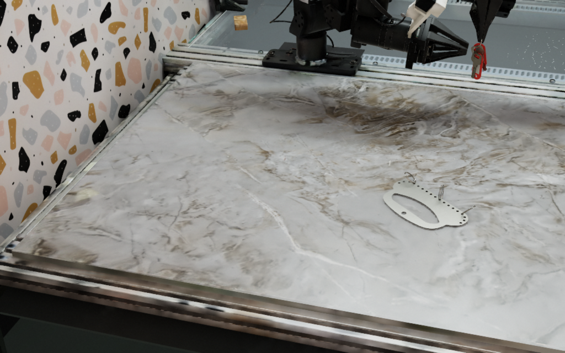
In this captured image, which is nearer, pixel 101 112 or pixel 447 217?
pixel 447 217

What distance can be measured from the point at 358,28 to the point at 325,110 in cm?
16.6

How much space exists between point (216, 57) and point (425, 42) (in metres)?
0.516

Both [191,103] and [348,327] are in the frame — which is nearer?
[348,327]

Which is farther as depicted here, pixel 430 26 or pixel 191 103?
pixel 191 103

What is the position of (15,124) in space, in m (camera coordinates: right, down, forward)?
(-0.424, -0.082, 1.415)

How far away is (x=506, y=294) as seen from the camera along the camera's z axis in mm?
1193

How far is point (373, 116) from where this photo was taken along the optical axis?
1.643 metres

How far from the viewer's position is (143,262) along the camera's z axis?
127.8 cm

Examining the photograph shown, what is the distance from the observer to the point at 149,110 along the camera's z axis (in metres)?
1.692

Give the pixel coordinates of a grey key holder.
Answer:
[448, 219]

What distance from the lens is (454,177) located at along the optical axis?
145.1cm

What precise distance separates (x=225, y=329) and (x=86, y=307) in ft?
0.707

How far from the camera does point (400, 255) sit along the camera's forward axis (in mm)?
1275

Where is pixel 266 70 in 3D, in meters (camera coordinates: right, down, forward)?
(-0.033, -0.217, 1.831)

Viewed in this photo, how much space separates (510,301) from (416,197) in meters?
0.274

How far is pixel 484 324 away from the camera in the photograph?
114.3 cm

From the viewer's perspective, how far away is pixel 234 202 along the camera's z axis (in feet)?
4.616
